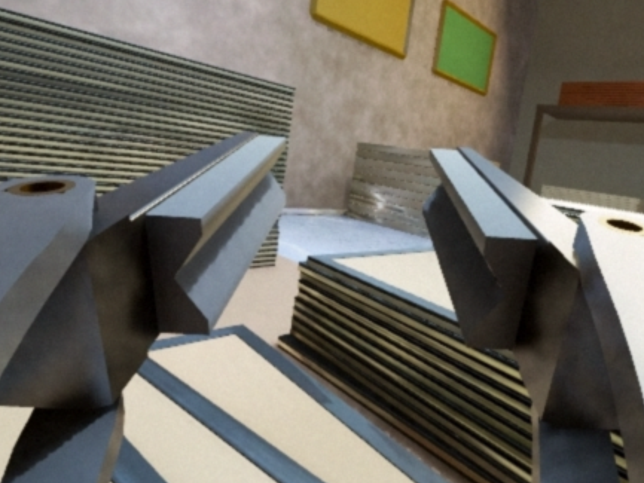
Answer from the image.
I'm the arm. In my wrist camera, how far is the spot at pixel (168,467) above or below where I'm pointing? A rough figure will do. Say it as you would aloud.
down: eight inches

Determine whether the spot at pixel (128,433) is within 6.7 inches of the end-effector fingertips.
no

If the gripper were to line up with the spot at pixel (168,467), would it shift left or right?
left

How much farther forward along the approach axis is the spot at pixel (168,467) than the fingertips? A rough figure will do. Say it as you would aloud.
three inches

